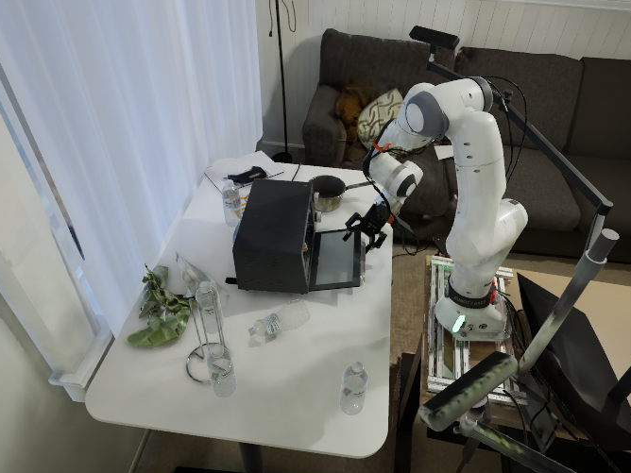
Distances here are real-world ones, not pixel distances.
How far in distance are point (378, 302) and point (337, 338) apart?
7.58 inches

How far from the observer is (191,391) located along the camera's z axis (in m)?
1.237

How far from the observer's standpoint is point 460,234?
106.5 cm

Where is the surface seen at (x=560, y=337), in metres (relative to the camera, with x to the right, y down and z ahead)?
(0.644, 0.265, 1.187)

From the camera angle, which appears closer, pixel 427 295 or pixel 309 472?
pixel 427 295

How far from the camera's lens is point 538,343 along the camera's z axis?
110.4 cm

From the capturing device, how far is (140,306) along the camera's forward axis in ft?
4.688

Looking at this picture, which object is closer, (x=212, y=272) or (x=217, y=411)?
(x=217, y=411)

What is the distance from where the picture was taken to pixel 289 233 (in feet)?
4.570

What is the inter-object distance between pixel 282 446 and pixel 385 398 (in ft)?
0.970

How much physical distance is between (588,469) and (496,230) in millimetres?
1116

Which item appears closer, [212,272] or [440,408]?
[440,408]

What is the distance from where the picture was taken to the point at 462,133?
1011 millimetres

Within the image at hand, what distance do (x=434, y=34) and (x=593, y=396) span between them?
1.112 meters

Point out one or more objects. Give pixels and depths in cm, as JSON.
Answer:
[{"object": "water bottle", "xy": [221, 382], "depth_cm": 115.9}, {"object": "empty bottle", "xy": [292, 320], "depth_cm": 134.0}, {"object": "black toaster oven", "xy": [280, 220], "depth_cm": 143.6}, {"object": "green leafy bag", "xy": [164, 329], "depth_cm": 133.6}]

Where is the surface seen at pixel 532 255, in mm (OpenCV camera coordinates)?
(1295, 112, 2691)

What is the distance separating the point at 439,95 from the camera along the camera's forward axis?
102.7 cm

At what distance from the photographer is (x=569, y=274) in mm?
2587
